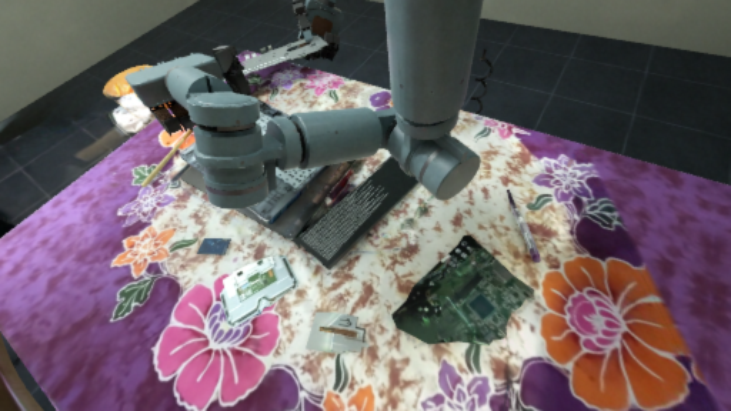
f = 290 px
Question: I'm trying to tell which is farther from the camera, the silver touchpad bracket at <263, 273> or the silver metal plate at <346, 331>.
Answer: The silver touchpad bracket

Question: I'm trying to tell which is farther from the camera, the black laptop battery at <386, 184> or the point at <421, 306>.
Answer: The black laptop battery at <386, 184>

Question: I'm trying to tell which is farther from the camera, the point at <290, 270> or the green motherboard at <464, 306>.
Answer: The point at <290, 270>

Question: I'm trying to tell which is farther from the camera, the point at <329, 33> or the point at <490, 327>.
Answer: The point at <329, 33>

